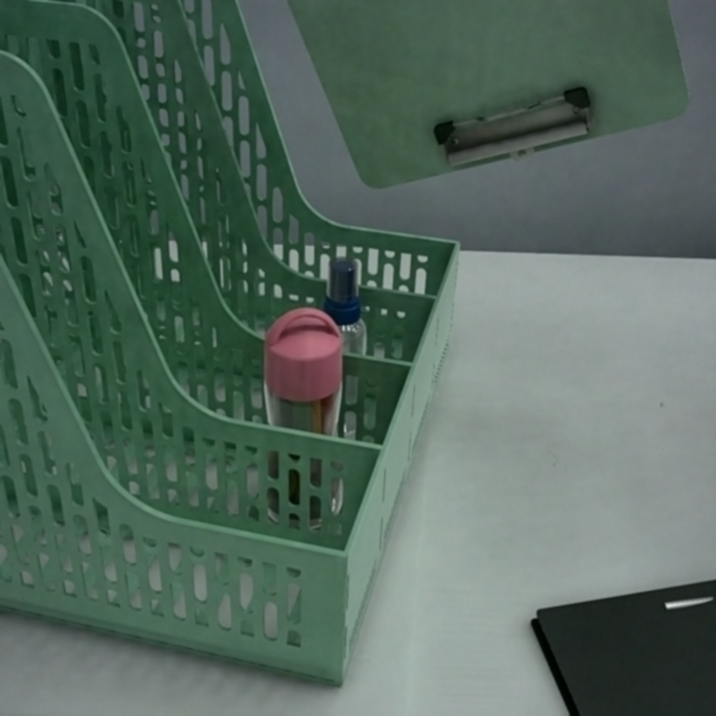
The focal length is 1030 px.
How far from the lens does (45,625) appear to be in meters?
0.549

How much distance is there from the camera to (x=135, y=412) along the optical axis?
0.564m

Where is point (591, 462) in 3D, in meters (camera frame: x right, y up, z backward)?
(0.154, -0.069, -0.676)

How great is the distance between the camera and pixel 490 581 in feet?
1.921

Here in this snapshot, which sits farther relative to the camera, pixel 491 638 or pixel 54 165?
pixel 491 638

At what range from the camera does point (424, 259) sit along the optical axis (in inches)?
35.39

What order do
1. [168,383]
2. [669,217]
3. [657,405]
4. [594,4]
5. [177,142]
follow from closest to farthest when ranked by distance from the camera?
[168,383] < [594,4] < [177,142] < [657,405] < [669,217]

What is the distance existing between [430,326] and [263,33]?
1.235ft

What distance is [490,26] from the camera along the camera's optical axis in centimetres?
61.1

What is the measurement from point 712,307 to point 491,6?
364mm

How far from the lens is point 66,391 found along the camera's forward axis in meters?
0.461

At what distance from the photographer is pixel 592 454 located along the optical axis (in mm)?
684

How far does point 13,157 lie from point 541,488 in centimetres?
37.1

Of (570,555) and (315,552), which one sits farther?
(570,555)

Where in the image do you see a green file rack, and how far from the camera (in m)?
(66, 117), 0.567 m

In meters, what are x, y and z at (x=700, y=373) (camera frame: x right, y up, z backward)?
(0.256, -0.011, -0.767)

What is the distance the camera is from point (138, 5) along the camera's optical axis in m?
0.868

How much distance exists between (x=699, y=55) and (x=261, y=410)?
52.2cm
